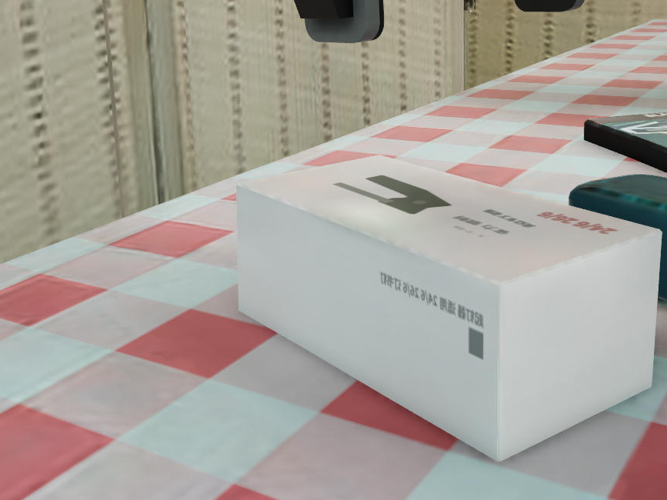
Measure longest side of the small white box @ (413,248). Report lengths in cm. Digits only. 13.7
What's the distance from my viewpoint to the small white box @ (413,248)? Report lengths in cm. Digits only. 24.4
